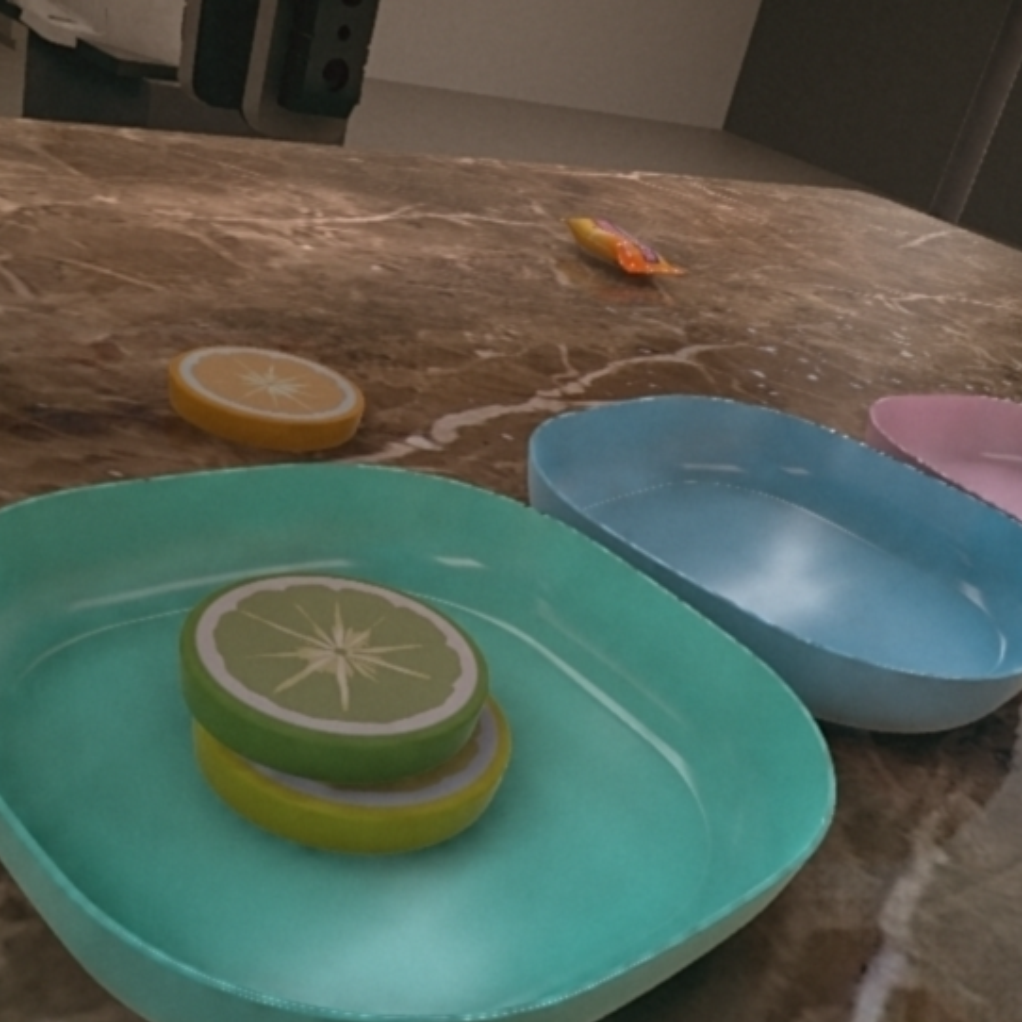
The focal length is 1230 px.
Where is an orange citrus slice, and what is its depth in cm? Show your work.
Pixel: (251, 398)
Edges: (170, 382), (361, 414)
Apparent size = √((361 − 170)² + (414 − 382)²) = 194 px
Physical size ≈ 4.8 cm
Distance = focal length × physical size / apparent size = 1230 × 4.8 / 194 = 30.4 cm
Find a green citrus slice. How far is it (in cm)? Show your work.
Pixel: (393, 692)
Edges: (179, 652), (484, 703)
Apparent size = √((484 − 179)² + (703 − 652)²) = 309 px
Physical size ≈ 4.8 cm
Distance = focal length × physical size / apparent size = 1230 × 4.8 / 309 = 19.1 cm
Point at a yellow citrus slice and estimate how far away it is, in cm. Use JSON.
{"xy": [444, 806], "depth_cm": 18.8}
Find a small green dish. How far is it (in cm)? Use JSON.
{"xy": [129, 862], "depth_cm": 17.3}
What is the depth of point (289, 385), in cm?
32.8
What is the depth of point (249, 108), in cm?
24.1
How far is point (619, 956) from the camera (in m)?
0.182
